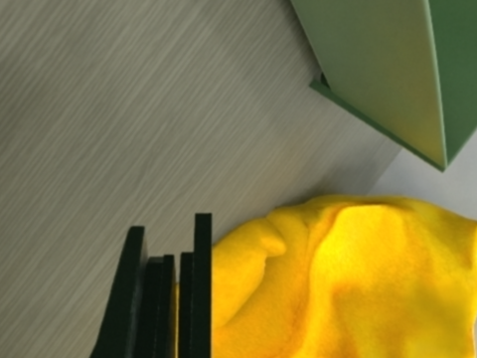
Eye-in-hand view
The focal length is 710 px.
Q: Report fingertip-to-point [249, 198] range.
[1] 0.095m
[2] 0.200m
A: [2]
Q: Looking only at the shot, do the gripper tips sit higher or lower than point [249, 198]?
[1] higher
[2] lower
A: [2]
